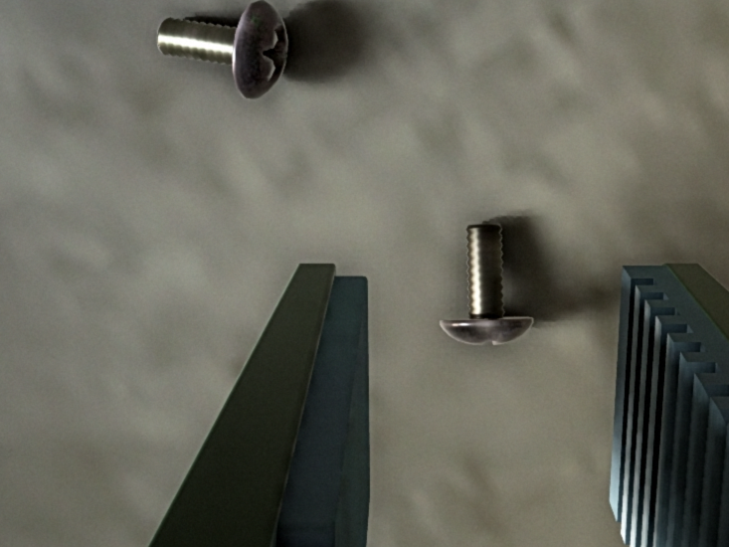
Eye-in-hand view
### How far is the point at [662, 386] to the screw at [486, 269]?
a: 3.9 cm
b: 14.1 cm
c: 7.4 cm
a

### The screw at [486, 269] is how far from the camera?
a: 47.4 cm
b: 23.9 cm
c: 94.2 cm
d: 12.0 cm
d

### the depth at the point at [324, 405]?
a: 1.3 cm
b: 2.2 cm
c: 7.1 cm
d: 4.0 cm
c

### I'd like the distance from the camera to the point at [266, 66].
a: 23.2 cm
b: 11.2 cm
b

